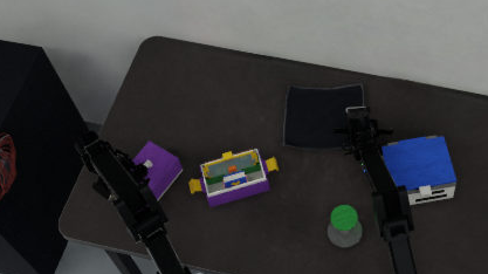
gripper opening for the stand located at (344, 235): 0.3 feet
